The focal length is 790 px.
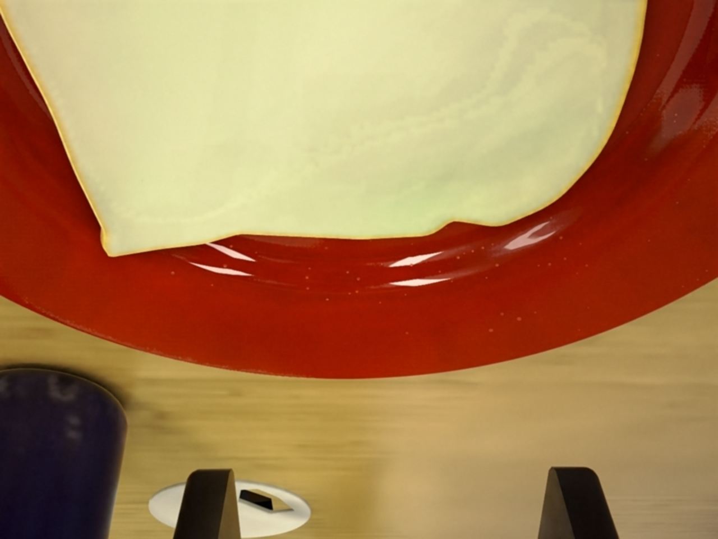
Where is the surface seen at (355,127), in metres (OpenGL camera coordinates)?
(-0.001, 0.033, -0.183)

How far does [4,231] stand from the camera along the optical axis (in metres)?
0.222

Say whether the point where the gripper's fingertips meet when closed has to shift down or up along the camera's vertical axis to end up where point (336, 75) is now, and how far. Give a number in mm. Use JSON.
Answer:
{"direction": "up", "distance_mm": 78}

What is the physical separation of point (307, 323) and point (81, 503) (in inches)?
4.63

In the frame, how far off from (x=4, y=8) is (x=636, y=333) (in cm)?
24.2

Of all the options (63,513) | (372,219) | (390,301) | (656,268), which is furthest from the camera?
(63,513)

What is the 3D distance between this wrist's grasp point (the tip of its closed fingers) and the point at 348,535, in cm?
39.3

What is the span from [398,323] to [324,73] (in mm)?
114

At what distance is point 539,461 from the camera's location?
40.3cm

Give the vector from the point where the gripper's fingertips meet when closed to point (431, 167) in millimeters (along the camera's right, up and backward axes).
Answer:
(13, 62, -68)

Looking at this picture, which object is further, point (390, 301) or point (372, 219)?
point (390, 301)

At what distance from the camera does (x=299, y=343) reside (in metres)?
0.269

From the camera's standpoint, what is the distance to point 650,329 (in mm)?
301

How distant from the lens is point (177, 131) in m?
0.182

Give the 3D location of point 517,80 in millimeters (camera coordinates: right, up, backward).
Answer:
(35, 41, -173)

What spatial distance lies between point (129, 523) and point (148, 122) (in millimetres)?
363

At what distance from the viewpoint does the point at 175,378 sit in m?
0.331

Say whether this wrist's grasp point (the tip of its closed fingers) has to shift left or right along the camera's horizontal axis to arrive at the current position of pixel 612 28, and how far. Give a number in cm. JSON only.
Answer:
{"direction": "right", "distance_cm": 4.7}

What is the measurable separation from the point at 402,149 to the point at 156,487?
307 millimetres

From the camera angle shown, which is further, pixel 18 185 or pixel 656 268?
pixel 656 268

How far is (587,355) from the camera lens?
0.317 meters

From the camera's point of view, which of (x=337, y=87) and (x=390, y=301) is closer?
(x=337, y=87)

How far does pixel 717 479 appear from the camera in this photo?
16.69 inches

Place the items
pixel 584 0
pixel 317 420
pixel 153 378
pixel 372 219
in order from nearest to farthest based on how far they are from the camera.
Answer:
pixel 584 0 → pixel 372 219 → pixel 153 378 → pixel 317 420

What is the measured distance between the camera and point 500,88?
6.89 inches

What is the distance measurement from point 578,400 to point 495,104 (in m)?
0.206

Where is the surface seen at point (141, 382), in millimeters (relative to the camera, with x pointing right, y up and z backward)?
(-92, -48, -334)
